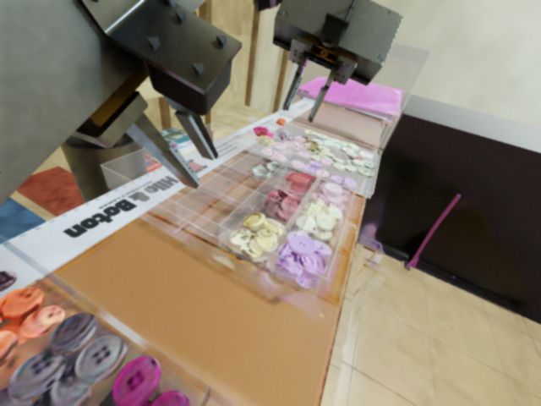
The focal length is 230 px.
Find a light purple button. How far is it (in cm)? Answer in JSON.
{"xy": [299, 241], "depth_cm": 20.9}
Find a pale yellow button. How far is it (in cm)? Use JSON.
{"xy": [315, 207], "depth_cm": 26.1}
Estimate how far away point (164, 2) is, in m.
0.080
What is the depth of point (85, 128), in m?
0.086
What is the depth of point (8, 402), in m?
0.106
